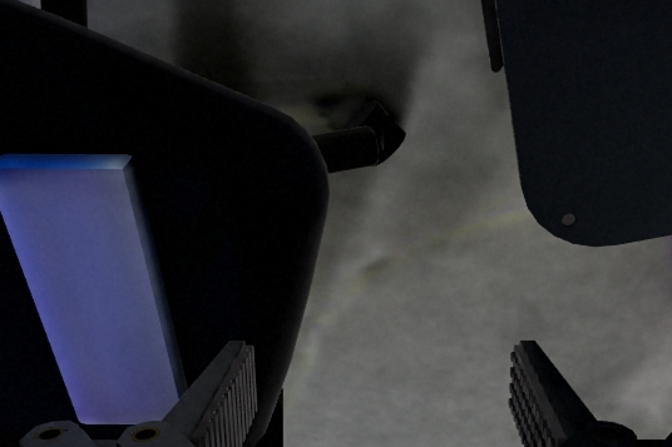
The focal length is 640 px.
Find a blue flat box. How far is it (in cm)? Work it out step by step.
Location: (127, 338)
Endpoints: (32, 299), (160, 269)
Size in pixels = sqrt((160 - 32)^2 + (299 - 269)^2) = 131 px
Actual size ≈ 5.9 cm
Distance = focal length * actual size / size in pixels = 640 * 5.9 / 131 = 28.8 cm
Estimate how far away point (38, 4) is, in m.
0.686
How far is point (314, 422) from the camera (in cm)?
104.0
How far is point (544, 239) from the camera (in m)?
0.850
